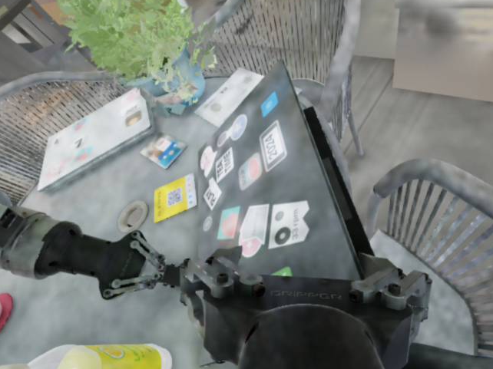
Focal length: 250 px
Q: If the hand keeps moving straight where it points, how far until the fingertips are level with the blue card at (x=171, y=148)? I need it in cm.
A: 33.0
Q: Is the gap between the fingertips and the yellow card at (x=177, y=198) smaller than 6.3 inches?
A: No
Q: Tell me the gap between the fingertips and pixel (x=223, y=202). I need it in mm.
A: 175
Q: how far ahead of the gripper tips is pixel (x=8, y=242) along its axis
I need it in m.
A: 0.032
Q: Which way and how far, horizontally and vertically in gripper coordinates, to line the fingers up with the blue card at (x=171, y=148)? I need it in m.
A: left by 0.275, up by 0.117
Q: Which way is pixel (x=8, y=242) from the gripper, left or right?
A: left
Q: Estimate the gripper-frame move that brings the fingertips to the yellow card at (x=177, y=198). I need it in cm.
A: left by 22.7, up by 1.6, forward by 24.2
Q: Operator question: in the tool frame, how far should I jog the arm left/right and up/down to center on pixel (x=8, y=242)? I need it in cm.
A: left by 32.0, down by 1.0
